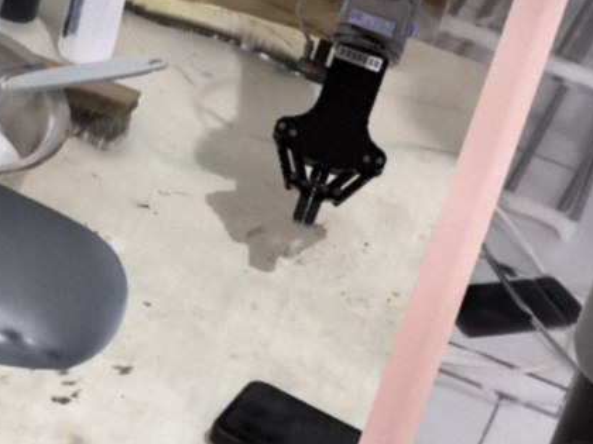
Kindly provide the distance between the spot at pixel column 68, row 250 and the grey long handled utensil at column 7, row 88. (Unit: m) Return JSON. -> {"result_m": 0.69}
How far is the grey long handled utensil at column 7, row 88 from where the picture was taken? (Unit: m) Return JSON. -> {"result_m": 2.58}
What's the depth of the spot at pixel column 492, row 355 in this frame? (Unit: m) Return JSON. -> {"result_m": 3.86}
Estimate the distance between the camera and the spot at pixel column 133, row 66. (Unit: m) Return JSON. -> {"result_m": 2.58}
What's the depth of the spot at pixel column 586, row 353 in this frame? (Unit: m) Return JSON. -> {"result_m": 2.39}
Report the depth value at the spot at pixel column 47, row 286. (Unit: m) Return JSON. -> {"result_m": 1.88}
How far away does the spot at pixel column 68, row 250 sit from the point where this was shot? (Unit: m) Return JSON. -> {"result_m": 1.90}
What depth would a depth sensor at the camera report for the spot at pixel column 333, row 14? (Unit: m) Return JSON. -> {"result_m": 2.85}
